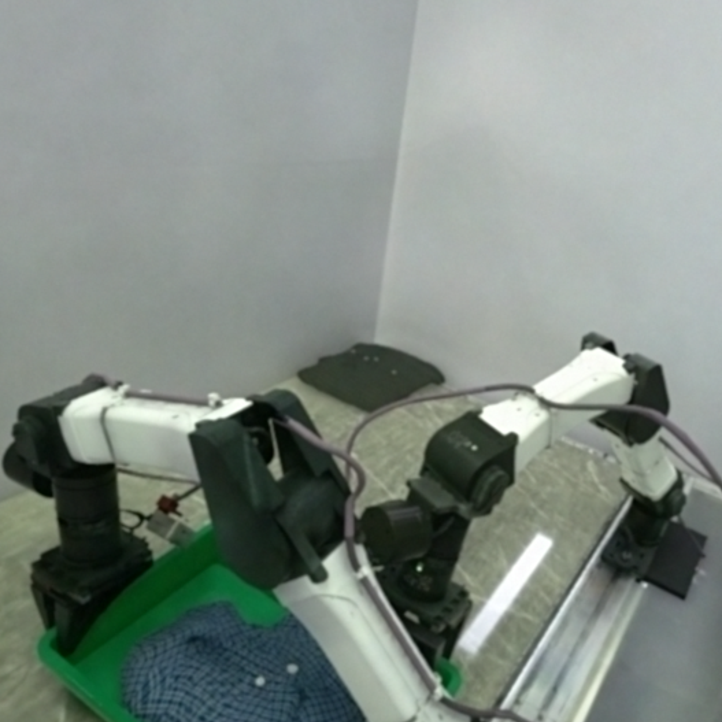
Which one is less deep in the scene, point (29, 699) or point (382, 656)?
A. point (29, 699)
B. point (382, 656)
B.

Looking at this photo, is point (387, 696) farther from the camera than point (415, 566)?
A. No
B. Yes
A.

Is point (374, 693) at a shallower depth than point (110, 561)?
A. Yes
B. No
A.

Depth reading at point (710, 678)?
A. 700 mm
B. 403 mm
A.

distance point (29, 699) and point (374, 693)
A. 65 mm
B. 413 mm
C. 223 mm
D. 121 mm
B.

